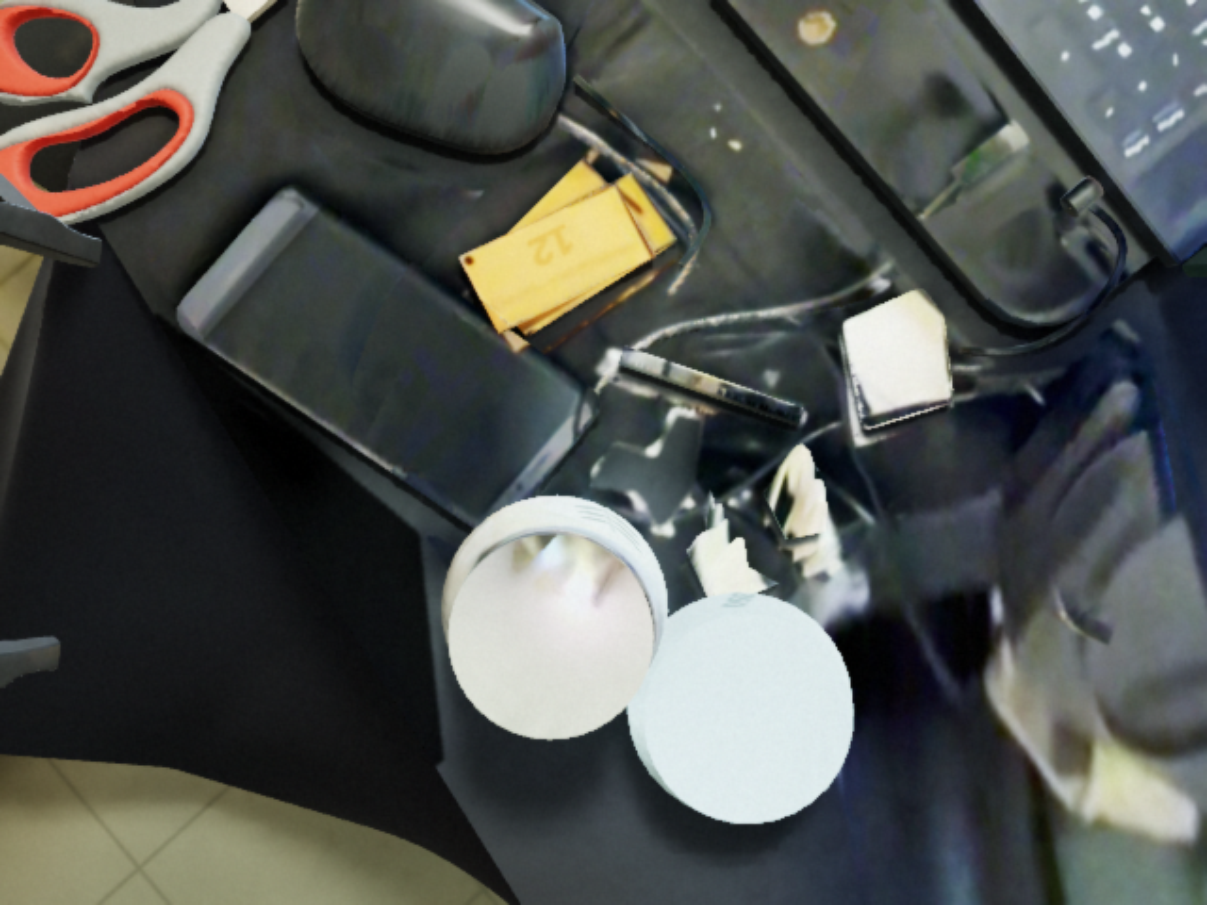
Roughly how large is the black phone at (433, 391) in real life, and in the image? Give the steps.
Actual size ≈ 15.5 cm
Endpoints: (228, 248), (549, 473)
Size in the image = sqrt((549 - 228)^2 + (473 - 248)^2) = 392 px
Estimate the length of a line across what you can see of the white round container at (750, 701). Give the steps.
Actual size ≈ 8.2 cm
Endpoints: (699, 811), (794, 607)
Size in the image = sqrt((794 - 699)^2 + (811 - 607)^2) = 225 px
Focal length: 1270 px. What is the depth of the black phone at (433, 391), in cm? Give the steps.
Depth = focal length * actual size / size in the image = 1270 * 15.5 / 392 = 50.2 cm
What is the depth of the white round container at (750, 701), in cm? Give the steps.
Depth = focal length * actual size / size in the image = 1270 * 8.2 / 225 = 46.3 cm
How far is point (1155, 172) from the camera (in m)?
0.492
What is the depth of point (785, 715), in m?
0.459
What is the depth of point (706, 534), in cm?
50.2
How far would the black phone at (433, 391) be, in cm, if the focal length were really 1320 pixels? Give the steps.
Depth = focal length * actual size / size in the image = 1320 * 15.5 / 392 = 52.2 cm
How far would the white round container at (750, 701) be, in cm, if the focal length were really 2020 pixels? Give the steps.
Depth = focal length * actual size / size in the image = 2020 * 8.2 / 225 = 73.6 cm
